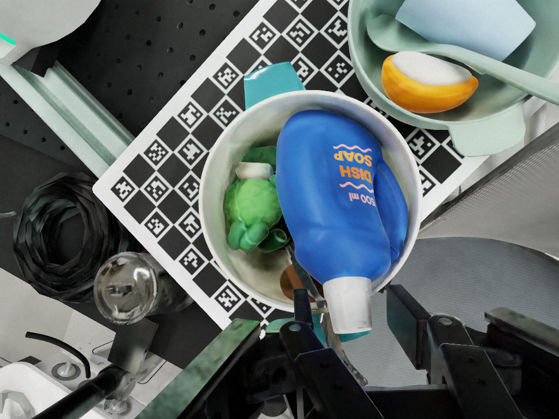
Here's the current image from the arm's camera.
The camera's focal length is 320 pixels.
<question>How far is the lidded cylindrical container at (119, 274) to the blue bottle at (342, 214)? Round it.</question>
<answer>Between the lidded cylindrical container at (119, 274) and the blue bottle at (342, 214), the distance is 7 inches.</answer>
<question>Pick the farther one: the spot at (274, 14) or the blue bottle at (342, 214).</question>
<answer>Of the spot at (274, 14) and the blue bottle at (342, 214), the more distant from the viewpoint is the spot at (274, 14).</answer>
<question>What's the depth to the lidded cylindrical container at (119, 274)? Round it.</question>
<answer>The camera is separated from the lidded cylindrical container at (119, 274) by 10 inches.</answer>
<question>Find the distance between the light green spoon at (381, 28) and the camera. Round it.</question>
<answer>The depth at the light green spoon at (381, 28) is 9 inches.</answer>
